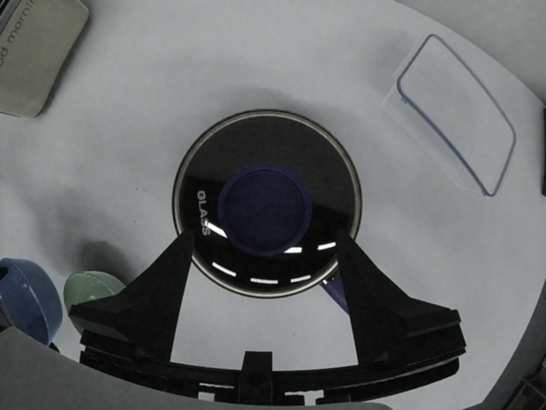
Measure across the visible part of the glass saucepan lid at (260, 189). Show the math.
True size: about 16.6 cm
Edges: (226, 121), (309, 287)
Size in pixels = sqrt((309 - 226)^2 + (287 - 121)^2) = 186 px
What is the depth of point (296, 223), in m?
0.160
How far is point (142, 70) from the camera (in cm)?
28.5
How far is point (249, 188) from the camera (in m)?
0.159
